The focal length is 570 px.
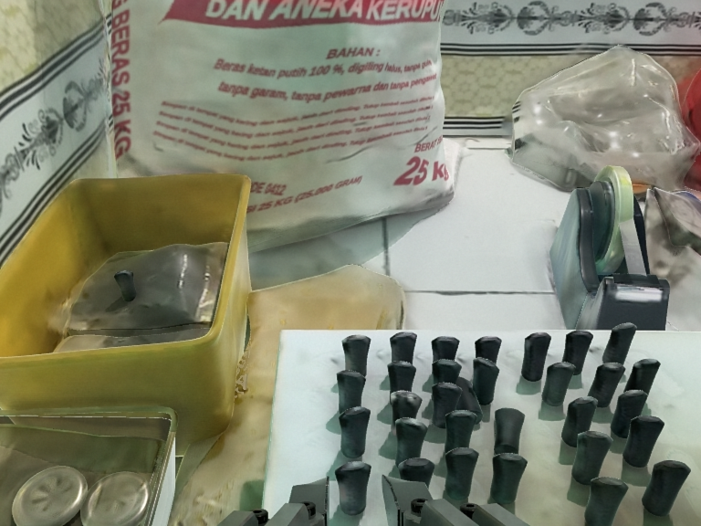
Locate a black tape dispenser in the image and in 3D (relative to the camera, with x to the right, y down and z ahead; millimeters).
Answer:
[612, 226], at (221, -31, 479)

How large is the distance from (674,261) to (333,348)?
1.337 ft

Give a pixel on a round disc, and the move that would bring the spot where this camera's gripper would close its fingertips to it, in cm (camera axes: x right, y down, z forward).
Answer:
(68,496), offset (-15.7, 4.2, 9.0)

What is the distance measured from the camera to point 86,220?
1.610ft

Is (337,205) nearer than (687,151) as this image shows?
Yes

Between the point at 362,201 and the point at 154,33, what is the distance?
24.1 cm

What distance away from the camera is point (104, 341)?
41.0 centimetres

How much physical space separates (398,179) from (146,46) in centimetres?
26.2

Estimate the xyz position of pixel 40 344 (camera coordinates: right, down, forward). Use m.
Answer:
(-0.222, 0.058, 0.407)

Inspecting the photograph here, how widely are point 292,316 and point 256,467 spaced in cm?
14.2

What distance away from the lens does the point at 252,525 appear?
0.459 feet

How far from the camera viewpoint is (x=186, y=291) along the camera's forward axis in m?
0.433

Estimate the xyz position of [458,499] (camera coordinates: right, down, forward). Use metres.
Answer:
(0.044, 0.097, 0.234)

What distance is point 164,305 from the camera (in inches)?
16.73

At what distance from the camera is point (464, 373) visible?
29.5 centimetres

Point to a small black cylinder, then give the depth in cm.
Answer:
(357, 492), 22.2 cm

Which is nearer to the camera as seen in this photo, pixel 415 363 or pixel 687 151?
pixel 415 363

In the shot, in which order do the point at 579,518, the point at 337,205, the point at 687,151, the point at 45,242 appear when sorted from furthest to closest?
the point at 687,151, the point at 337,205, the point at 45,242, the point at 579,518

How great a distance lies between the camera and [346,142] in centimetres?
50.0

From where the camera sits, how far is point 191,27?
17.67 inches
